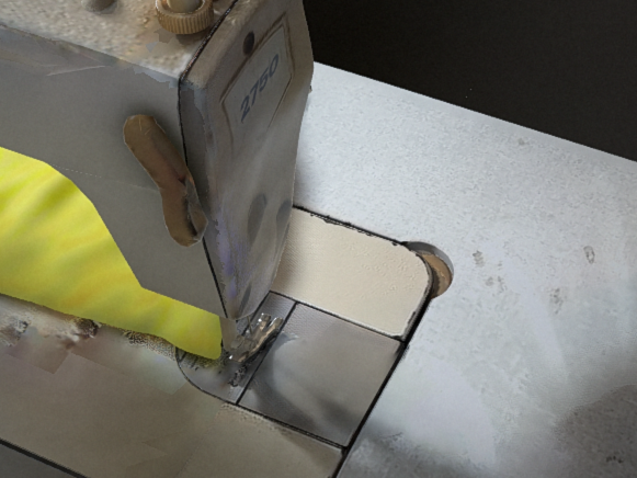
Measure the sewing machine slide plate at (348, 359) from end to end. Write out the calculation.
Physical span: about 5.7 cm
Edges: (267, 353), (376, 396)
Apparent span = sqrt((376 - 267)^2 + (396 - 353)^2) = 117 px
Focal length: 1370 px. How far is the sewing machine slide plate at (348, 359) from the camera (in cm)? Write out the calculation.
Distance from the camera = focal length * physical span / apparent span = 1370 * 5.7 / 117 = 66.7 cm
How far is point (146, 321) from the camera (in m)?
0.674
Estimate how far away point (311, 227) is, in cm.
71.5
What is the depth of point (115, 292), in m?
0.688
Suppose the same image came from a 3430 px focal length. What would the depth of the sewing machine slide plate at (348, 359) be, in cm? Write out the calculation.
Distance from the camera = focal length * physical span / apparent span = 3430 * 5.7 / 117 = 167.1 cm
